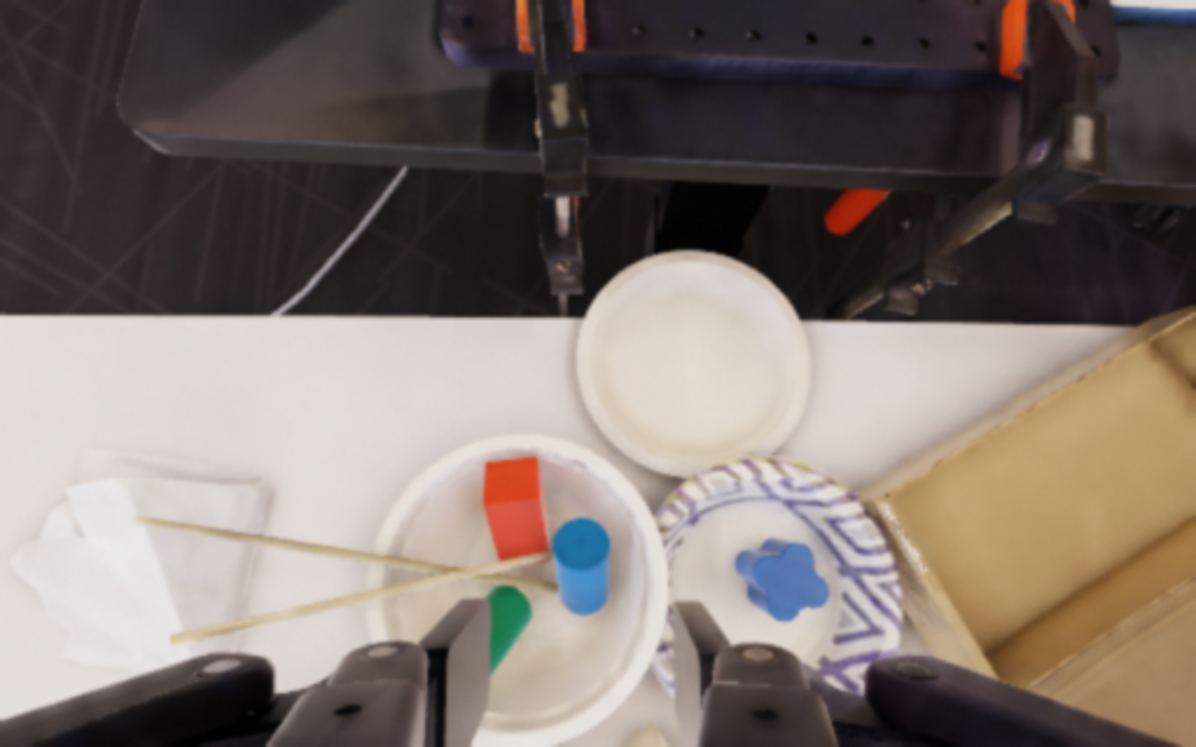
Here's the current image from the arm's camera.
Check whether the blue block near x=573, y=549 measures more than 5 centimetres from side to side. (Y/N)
N
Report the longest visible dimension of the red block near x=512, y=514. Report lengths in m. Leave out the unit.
0.056
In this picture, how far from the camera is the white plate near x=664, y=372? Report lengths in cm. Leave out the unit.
38.0
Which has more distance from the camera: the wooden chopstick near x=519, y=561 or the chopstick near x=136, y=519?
wooden chopstick
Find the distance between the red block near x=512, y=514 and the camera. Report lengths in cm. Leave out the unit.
30.0
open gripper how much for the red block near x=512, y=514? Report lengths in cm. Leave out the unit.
3.1
